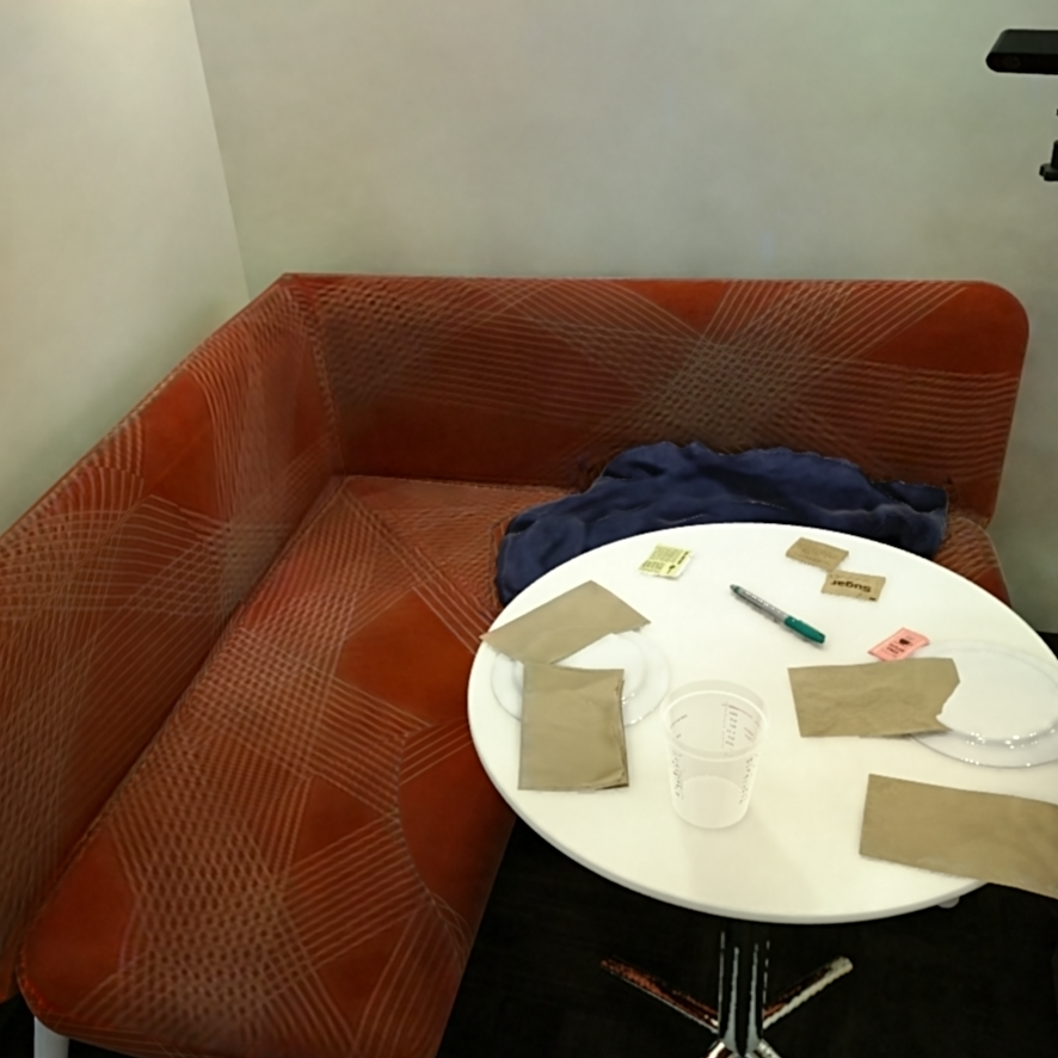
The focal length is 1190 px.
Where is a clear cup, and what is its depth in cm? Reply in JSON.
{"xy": [736, 727], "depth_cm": 109.0}
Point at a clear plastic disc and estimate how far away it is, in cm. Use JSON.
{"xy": [637, 651], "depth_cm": 127.4}
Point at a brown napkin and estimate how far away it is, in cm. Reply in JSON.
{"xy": [1013, 855], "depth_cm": 102.3}
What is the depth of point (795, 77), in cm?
181.5
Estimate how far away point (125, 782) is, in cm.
164.3
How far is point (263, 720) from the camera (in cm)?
169.1
